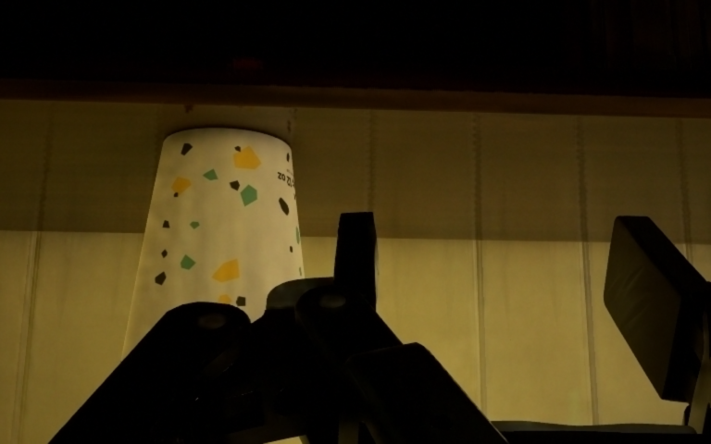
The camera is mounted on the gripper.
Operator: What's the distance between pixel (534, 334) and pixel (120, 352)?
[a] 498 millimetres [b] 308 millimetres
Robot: b
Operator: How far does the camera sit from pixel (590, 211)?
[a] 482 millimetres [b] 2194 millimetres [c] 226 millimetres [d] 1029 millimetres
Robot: a
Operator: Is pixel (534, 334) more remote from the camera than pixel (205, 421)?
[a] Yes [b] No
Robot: a
